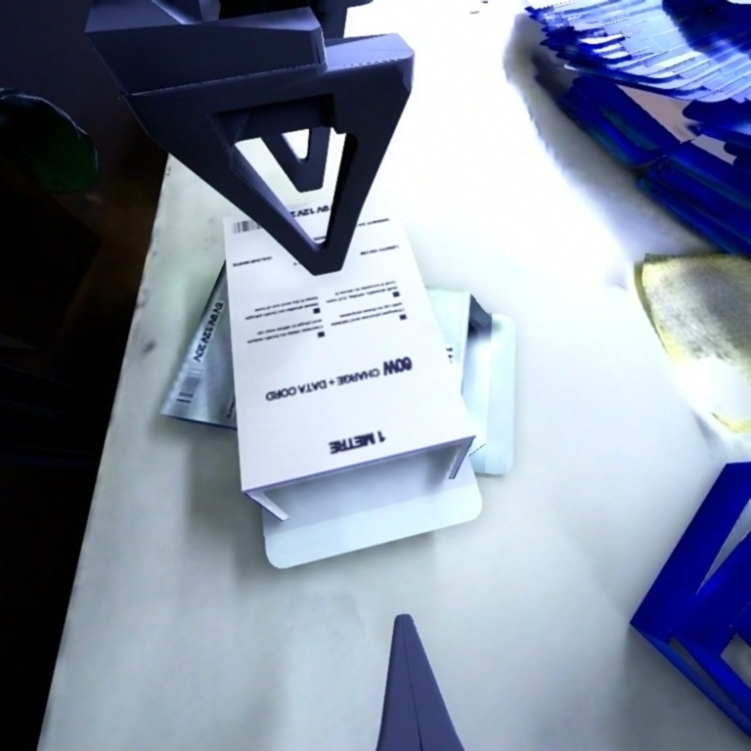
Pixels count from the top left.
vertical offset, wrist-cam image, gripper line to the spot at pixel (284, 117)
1: down: 0.145 meters
2: up: 0.145 meters
2
vertical offset, wrist-cam image, gripper line to the spot at pixel (355, 203)
1: up: 0.129 meters
2: down: 0.129 meters
1
vertical offset, wrist-cam image, gripper line to the spot at pixel (669, 638)
1: up: 0.031 meters
2: down: 0.031 meters
2
Would you say the spot at pixel (284, 117) is left or right of the gripper?
1: left
2: right
1
By how much should the gripper move forward to bring its tips level with the spot at pixel (669, 638) (m)?
0.015 meters
